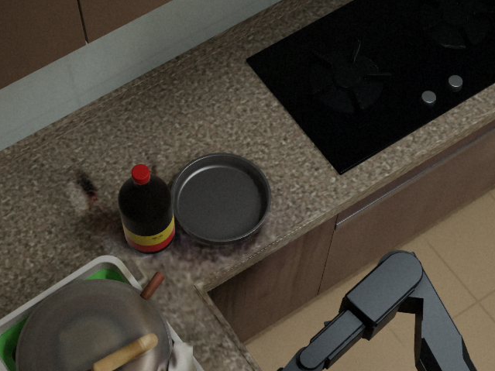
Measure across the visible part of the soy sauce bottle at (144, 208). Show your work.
True span ≈ 12.3 cm
Edge pixels: (120, 214), (172, 203)
Span in pixels = √((172 - 120)² + (214 - 203)²) = 53 px
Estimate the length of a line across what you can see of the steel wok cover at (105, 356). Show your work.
True span ≈ 33.8 cm
Edge pixels: (17, 344), (168, 366)
Span in pixels = √((168 - 17)² + (366 - 344)²) = 153 px
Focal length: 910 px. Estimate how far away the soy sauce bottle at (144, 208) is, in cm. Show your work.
Distance from the camera = focal length · true span / span in pixels = 910 · 12.3 / 53 = 211.2 cm
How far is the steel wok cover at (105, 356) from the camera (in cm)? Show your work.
Distance from the camera = focal length · true span / span in pixels = 910 · 33.8 / 153 = 201.0 cm
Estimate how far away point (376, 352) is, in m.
2.947
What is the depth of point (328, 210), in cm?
227.7
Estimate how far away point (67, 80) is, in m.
2.244
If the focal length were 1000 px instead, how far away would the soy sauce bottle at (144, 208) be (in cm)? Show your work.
Distance from the camera = focal length · true span / span in pixels = 1000 · 12.3 / 53 = 232.1 cm
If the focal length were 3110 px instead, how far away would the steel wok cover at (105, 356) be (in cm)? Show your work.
Distance from the camera = focal length · true span / span in pixels = 3110 · 33.8 / 153 = 687.0 cm
